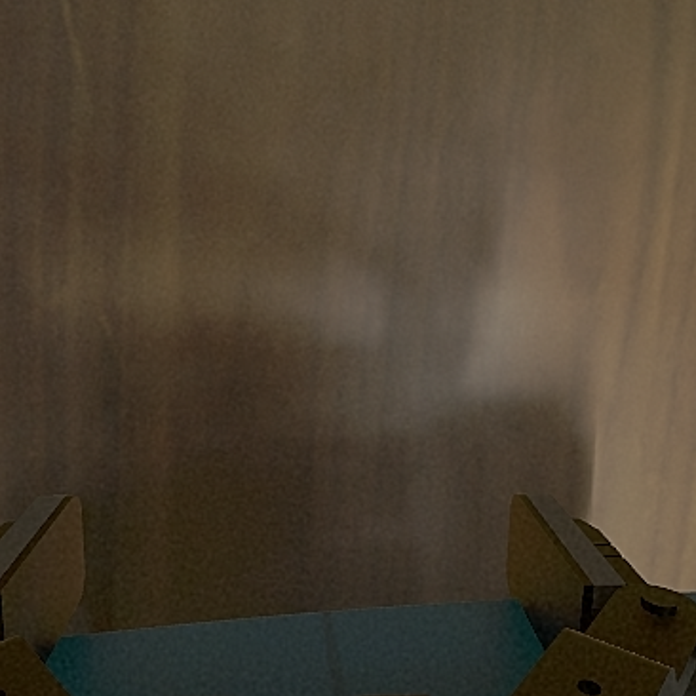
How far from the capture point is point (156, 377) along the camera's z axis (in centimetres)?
16.5

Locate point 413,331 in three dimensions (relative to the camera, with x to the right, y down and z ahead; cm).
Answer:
(1.6, -0.4, 17.3)

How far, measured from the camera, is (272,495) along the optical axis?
0.578 ft

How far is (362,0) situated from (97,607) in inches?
6.10

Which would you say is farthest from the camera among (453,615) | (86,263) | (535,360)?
(535,360)

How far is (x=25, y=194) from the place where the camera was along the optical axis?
0.152 meters

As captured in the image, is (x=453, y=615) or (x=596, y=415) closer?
(x=453, y=615)

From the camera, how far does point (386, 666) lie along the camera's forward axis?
12.1 cm

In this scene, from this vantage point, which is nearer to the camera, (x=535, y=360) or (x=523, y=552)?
(x=523, y=552)

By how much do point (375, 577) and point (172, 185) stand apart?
0.359 feet

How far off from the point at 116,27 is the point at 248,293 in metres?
0.063

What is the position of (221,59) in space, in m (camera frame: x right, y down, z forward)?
(-0.027, -0.062, 0.152)

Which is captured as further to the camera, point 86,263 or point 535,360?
point 535,360

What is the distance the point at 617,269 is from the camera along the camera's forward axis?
17.7cm

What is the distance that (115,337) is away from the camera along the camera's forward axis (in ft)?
0.531

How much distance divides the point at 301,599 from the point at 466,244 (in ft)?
0.324

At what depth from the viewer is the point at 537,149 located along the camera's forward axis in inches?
6.59

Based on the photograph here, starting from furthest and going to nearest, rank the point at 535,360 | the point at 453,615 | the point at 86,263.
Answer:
the point at 535,360, the point at 86,263, the point at 453,615

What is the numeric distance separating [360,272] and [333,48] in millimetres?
50

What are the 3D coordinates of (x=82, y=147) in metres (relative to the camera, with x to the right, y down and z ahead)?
(-0.057, -0.043, 0.152)

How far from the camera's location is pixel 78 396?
16.3 centimetres

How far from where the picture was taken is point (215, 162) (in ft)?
0.514

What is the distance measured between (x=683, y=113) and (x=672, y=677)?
0.137m
